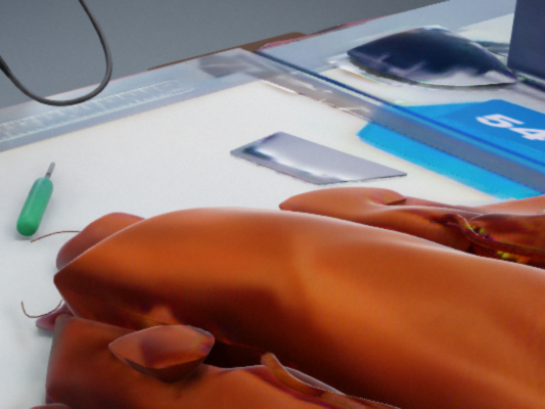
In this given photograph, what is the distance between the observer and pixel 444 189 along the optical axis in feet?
2.394

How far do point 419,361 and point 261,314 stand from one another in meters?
0.076

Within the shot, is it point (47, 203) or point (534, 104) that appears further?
point (534, 104)

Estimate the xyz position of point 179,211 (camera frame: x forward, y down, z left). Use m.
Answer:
(0.572, 0.003, 0.044)

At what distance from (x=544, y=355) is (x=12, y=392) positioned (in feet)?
0.755

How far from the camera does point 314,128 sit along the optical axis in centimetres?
80.8

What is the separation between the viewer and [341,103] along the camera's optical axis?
852 mm

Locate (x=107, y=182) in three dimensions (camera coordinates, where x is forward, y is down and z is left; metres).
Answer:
(0.714, -0.013, 0.096)

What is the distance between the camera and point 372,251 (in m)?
0.476

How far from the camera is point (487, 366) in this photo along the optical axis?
1.365ft

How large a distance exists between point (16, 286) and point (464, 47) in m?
0.464

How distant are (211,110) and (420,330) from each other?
1.353ft

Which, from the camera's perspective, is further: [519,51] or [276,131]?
[519,51]

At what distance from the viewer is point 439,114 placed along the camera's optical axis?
0.844 m

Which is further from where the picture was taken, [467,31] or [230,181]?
[467,31]

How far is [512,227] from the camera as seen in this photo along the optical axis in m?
0.558

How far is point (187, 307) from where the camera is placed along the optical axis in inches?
19.66
